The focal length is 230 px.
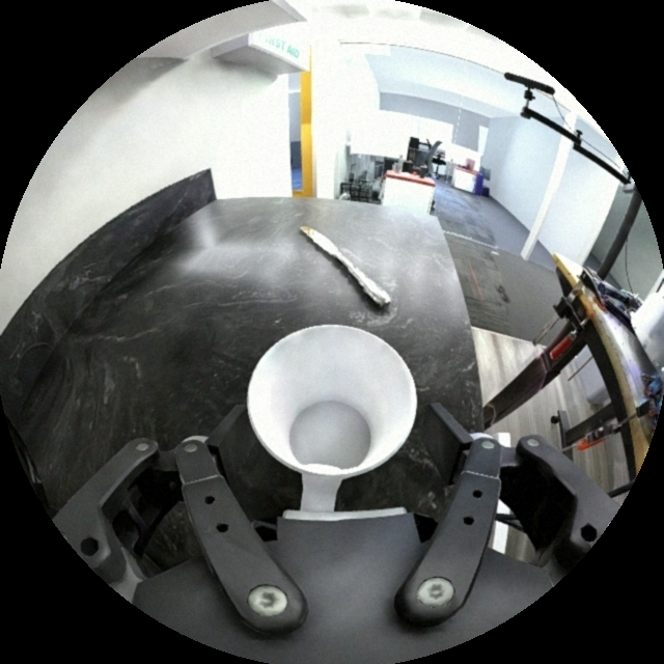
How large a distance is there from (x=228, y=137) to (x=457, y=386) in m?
0.839

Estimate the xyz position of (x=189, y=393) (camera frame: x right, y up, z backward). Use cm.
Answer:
(-12.7, -5.5, -17.5)

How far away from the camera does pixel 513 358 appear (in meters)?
1.238

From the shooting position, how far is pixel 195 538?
0.320 ft

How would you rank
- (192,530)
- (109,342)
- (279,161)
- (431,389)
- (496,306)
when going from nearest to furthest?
(192,530) < (431,389) < (109,342) < (279,161) < (496,306)

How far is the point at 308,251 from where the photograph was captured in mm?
325

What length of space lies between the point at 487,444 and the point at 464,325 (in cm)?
20.7

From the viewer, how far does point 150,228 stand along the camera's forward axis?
1.205ft

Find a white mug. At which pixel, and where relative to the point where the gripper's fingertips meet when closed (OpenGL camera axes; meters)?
(306, 415), offset (-0.022, -0.018, -0.045)

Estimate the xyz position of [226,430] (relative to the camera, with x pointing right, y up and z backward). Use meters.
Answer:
(-0.041, -0.038, -0.079)

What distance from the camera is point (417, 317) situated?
0.790ft

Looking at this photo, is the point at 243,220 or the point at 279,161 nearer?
the point at 243,220

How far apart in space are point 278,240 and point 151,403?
295 millimetres

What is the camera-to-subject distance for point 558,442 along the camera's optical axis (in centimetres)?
81.8

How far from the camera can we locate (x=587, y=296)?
0.919 ft

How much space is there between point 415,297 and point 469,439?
0.711 feet

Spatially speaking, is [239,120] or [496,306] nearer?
[239,120]

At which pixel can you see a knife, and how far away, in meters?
(370, 288), 0.254 meters

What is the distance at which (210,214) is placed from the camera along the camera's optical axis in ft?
1.518
